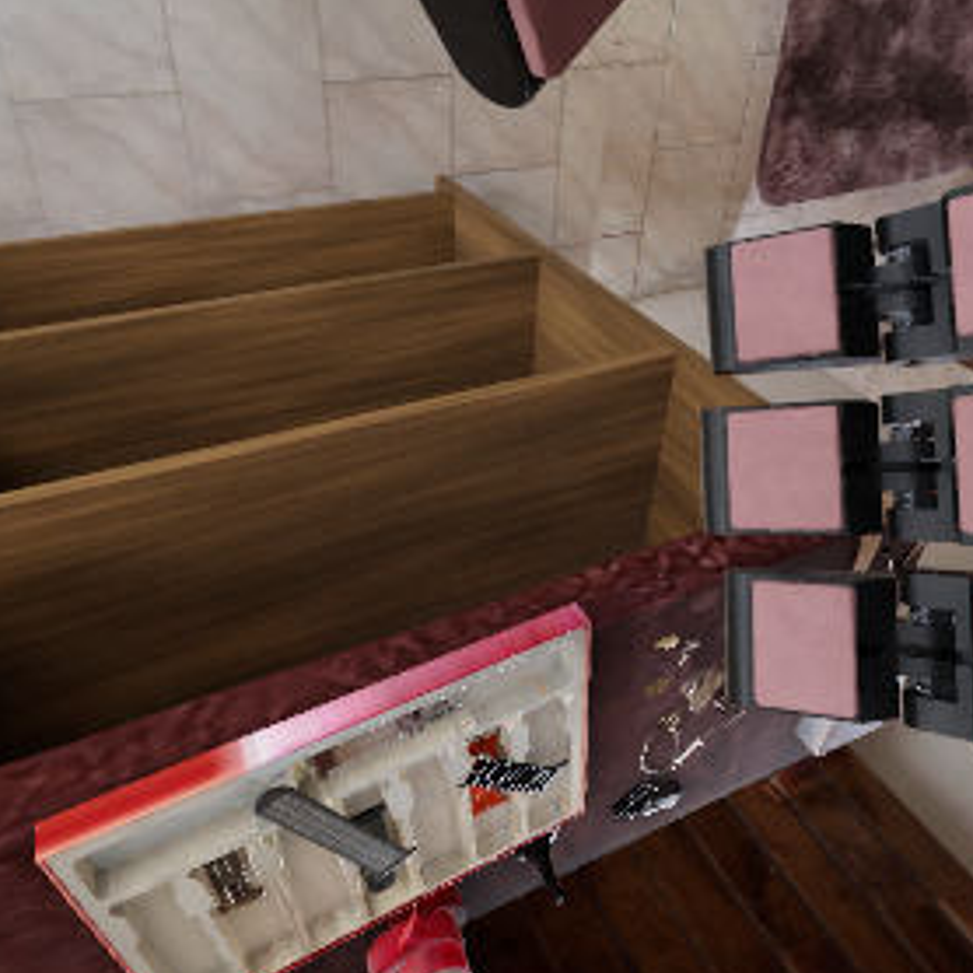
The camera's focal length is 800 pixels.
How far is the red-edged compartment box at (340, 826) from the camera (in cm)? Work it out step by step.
Actual size ~ 32.5 cm
Endpoints: (92, 930), (587, 724)
Apparent size = sqrt((587 - 92)**2 + (930 - 724)**2) = 536 px
Distance = focal length * actual size / apparent size = 800 * 32.5 / 536 = 48.5 cm
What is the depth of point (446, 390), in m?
1.218
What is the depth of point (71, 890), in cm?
42.5
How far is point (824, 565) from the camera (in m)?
0.641
